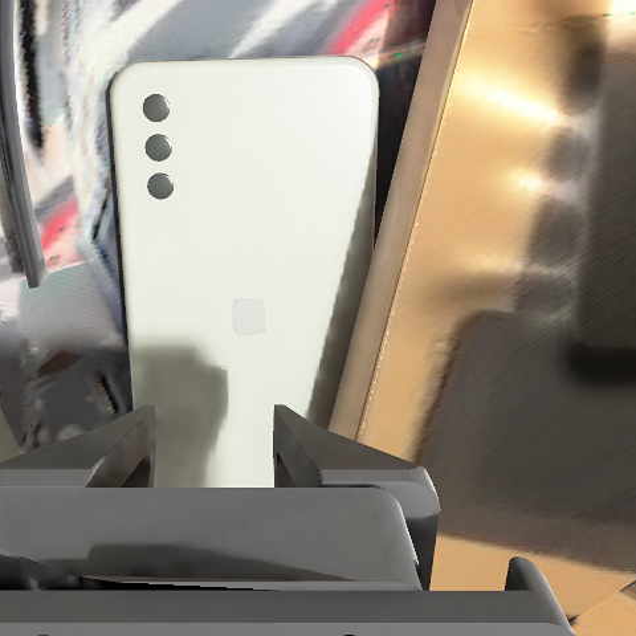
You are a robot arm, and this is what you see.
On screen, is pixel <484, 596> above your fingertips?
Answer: no
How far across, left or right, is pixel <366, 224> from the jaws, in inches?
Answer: 1.8 inches to the right
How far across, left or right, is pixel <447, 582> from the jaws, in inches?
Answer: 2.8 inches to the right
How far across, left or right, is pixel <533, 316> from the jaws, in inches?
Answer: 3.4 inches to the right
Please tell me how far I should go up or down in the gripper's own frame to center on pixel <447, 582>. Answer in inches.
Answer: 2.3 inches down
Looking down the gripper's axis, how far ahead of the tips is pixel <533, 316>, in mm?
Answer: 14 millimeters
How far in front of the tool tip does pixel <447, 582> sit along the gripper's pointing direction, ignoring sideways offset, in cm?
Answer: 0.6 centimeters
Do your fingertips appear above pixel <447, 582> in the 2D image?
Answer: yes
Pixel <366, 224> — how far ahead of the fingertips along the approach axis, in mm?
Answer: 44 millimeters
